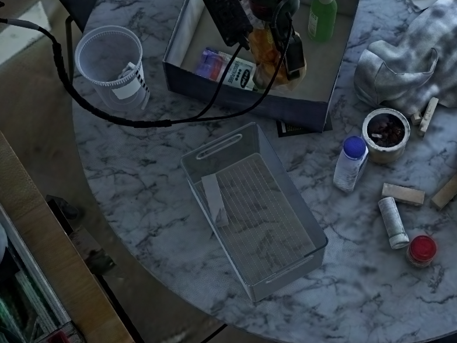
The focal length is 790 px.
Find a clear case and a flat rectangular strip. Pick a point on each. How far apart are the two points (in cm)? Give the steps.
Clear case: pixel (262, 241), depth ≈ 139.4 cm
Flat rectangular strip: pixel (210, 184), depth ≈ 142.0 cm
Offset in the image plane ≈ 13.6 cm
Depth offset = 142.0 - 139.4 = 2.6 cm
Straight-line distance = √(offset in the image plane² + depth offset²) = √(13.6² + 2.6²) = 13.8 cm
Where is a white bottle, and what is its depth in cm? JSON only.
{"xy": [344, 178], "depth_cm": 137.4}
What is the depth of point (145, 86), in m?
1.420
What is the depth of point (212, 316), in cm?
135.0
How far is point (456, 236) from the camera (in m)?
1.407
